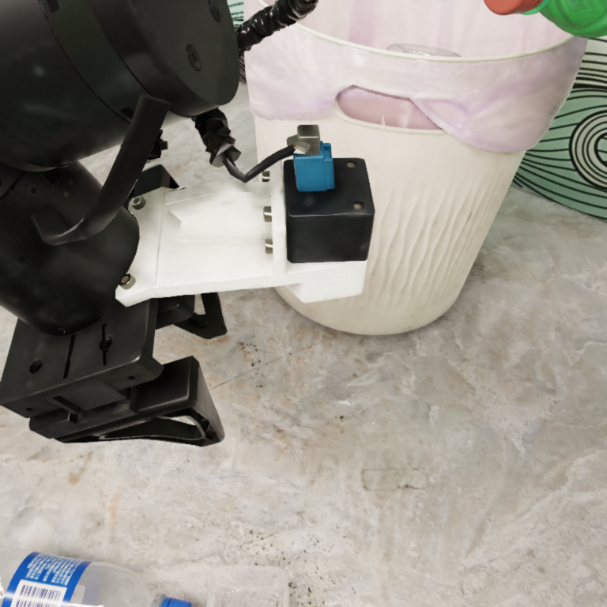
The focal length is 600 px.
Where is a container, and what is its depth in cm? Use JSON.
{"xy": [503, 89], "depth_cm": 39.5}
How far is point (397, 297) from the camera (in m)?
0.555
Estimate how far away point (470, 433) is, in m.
0.535
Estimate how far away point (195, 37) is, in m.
0.145
